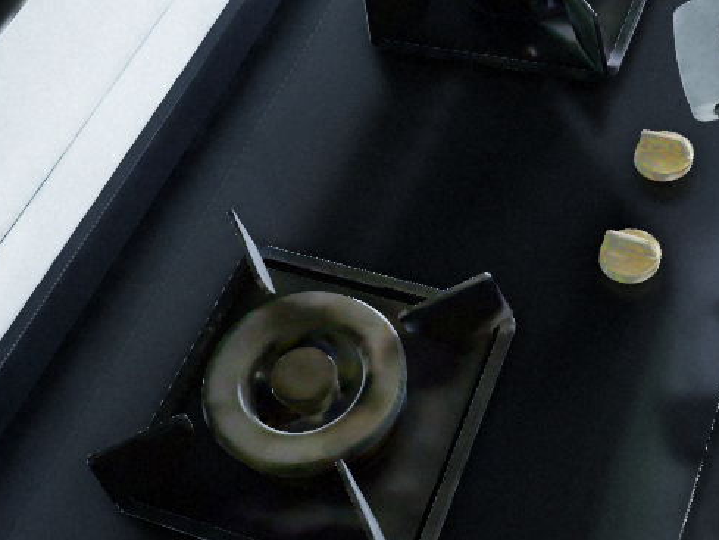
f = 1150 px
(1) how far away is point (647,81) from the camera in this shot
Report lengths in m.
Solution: Roughly 0.893m from the viewpoint.
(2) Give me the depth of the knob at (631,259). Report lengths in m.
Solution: 0.781m or so.
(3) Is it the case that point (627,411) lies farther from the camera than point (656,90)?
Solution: No.
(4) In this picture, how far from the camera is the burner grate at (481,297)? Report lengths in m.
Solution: Somewhere near 0.752m.
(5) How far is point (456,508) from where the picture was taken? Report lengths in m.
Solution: It's roughly 0.723m from the lens.
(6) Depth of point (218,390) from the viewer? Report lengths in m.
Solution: 0.747m or so.
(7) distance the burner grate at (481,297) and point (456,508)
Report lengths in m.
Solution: Approximately 0.136m.
